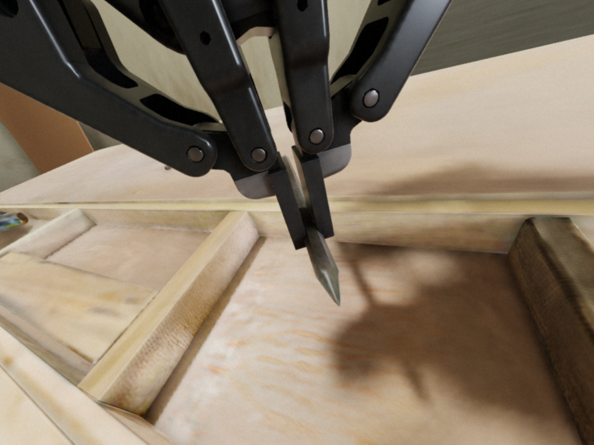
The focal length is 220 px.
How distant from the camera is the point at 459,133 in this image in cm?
22.4

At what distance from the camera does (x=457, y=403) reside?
0.104 meters

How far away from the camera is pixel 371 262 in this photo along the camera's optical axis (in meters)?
0.179

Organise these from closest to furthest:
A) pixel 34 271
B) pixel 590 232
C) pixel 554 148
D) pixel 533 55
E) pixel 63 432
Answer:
pixel 63 432 → pixel 590 232 → pixel 554 148 → pixel 34 271 → pixel 533 55

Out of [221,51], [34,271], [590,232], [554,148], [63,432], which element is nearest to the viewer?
[221,51]

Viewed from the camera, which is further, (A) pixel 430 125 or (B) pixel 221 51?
(A) pixel 430 125

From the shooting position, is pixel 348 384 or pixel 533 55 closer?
pixel 348 384

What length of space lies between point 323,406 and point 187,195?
0.262 m

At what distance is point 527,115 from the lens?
218mm

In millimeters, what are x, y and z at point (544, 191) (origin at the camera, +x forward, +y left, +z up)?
(138, -150, 19)

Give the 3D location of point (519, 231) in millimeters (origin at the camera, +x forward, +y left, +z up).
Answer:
(140, -137, -6)

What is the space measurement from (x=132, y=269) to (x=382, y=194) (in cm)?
28.6

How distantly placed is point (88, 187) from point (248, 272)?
1.651 ft

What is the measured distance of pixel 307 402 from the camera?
0.117m

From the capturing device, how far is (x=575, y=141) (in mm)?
169

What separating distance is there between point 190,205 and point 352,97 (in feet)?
0.819

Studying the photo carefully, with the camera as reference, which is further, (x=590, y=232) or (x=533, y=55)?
(x=533, y=55)

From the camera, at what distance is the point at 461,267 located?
0.157m

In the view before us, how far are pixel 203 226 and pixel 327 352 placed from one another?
0.678 feet

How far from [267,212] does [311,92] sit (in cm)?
15.7

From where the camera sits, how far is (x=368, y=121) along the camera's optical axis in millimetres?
70

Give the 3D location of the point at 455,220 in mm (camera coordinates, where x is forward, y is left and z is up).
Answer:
(153, -107, 2)

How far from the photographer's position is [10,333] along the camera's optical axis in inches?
6.55
